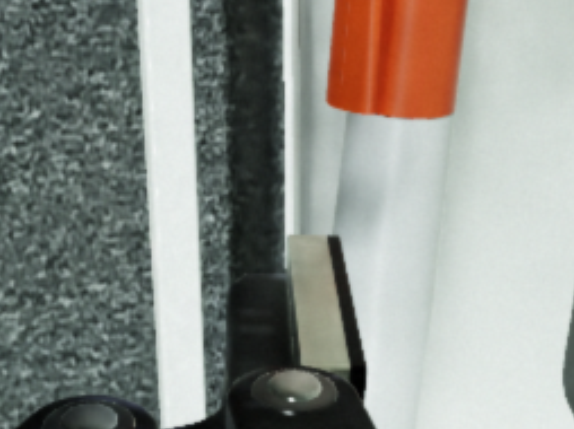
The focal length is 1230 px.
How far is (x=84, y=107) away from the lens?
33.71 inches

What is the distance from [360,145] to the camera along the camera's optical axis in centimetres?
17.6

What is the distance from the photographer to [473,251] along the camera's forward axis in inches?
7.99

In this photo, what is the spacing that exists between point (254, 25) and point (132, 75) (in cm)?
9.3

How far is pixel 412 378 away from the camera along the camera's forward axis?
0.19 meters

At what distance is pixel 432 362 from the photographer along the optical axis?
0.21m

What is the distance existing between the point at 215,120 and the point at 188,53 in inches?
9.68

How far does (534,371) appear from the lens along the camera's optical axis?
0.22 metres

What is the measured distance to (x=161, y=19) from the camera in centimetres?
63.5

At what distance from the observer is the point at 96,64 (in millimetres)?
848

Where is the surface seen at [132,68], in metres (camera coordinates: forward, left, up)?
(0.858, 0.107, 0.100)

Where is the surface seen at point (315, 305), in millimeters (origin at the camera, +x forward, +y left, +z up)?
(132, -3, -10)

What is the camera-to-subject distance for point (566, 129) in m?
0.20

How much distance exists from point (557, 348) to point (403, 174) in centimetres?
5.9

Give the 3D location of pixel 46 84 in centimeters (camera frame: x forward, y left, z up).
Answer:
(84.2, 16.4, 8.8)

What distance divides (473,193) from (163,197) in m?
0.48
